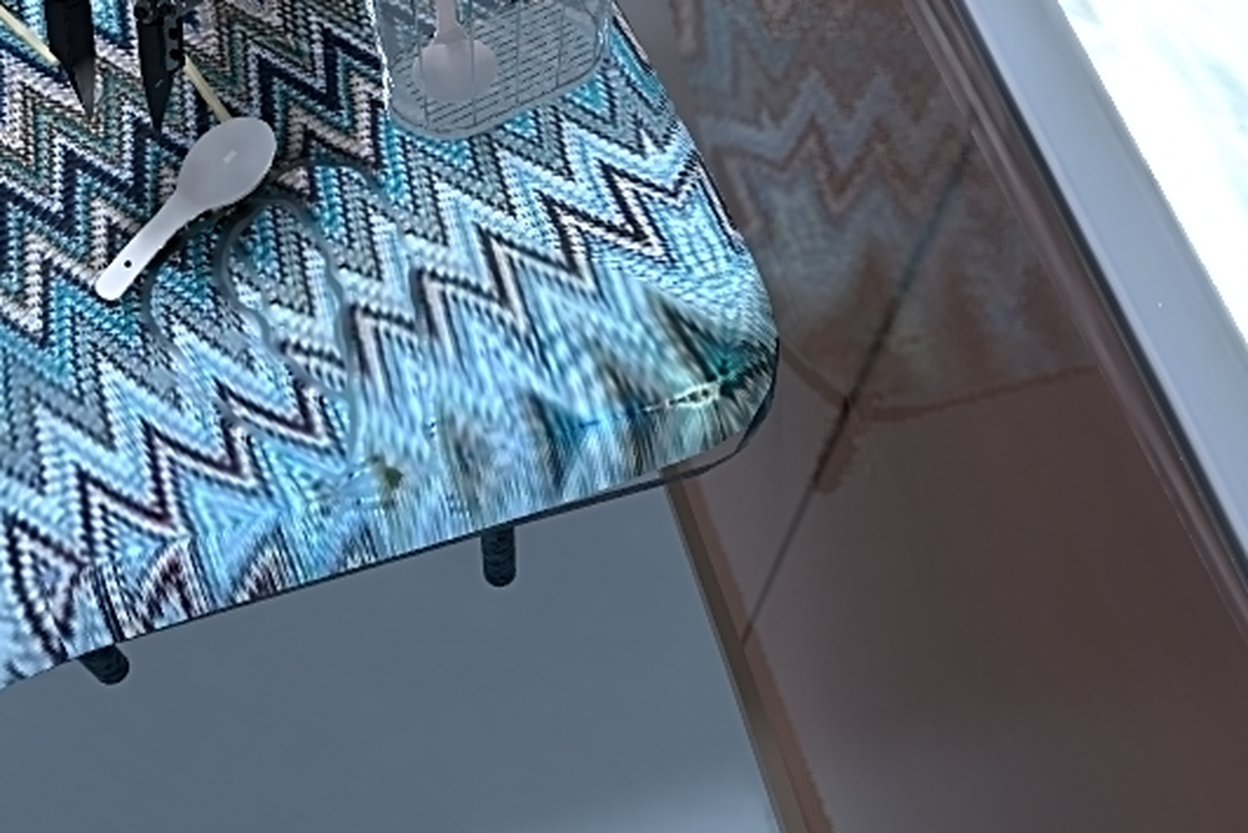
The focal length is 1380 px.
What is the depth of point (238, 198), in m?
0.766
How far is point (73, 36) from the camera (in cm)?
64.5
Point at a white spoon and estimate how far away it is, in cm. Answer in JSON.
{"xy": [233, 174], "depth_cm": 78.1}
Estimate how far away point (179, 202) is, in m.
0.760
